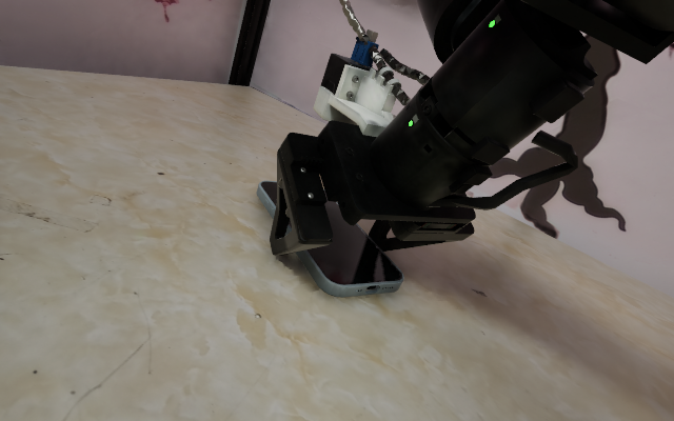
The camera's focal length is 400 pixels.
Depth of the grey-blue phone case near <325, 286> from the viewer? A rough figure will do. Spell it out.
Twenty-seven centimetres.

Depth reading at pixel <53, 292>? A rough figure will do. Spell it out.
Twenty centimetres.

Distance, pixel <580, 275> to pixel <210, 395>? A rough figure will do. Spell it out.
Forty-five centimetres.

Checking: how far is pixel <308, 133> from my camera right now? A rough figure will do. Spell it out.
Sixty-two centimetres.

